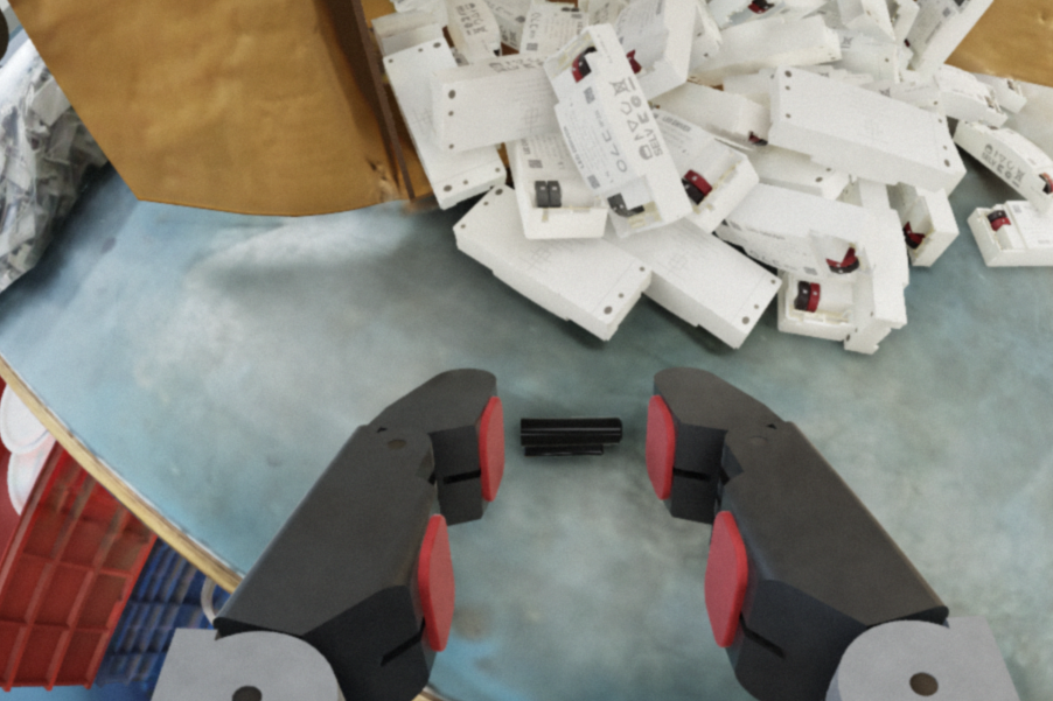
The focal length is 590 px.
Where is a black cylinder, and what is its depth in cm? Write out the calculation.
Pixel: (555, 429)
Opposite edges: (520, 437), (622, 436)
Size in the image = sqrt((622 - 520)^2 + (437 - 436)^2) = 102 px
Actual size: about 4.3 cm
Depth = focal length * actual size / size in the image = 590 * 4.3 / 102 = 24.9 cm
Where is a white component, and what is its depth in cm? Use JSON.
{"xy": [822, 243], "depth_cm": 23.3}
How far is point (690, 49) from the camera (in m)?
0.268
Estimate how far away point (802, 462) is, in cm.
15.5
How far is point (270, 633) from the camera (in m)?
0.095
